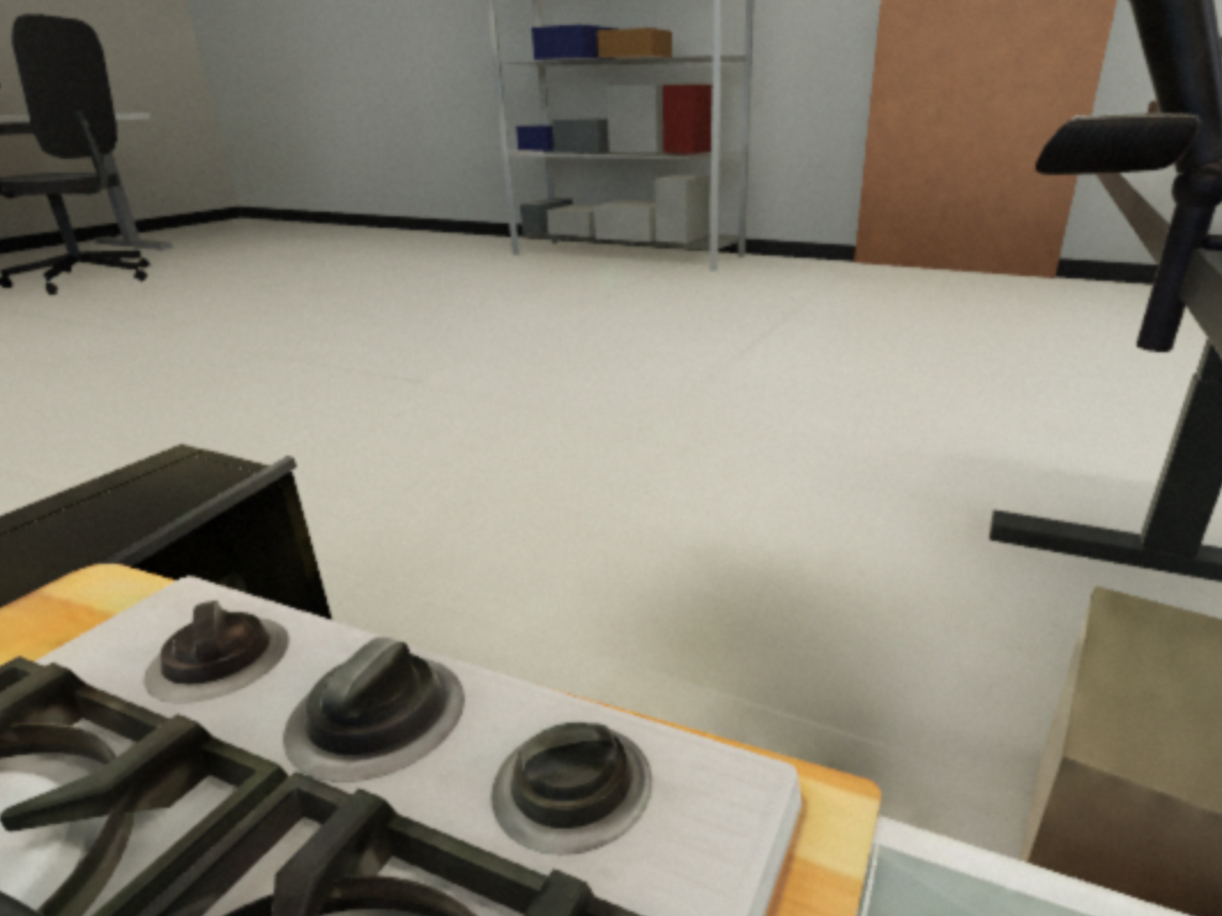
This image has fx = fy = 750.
**Question:** Grasp planning: width of the stove knob @ [562, 774]?
**Answer:** 1.5 inches

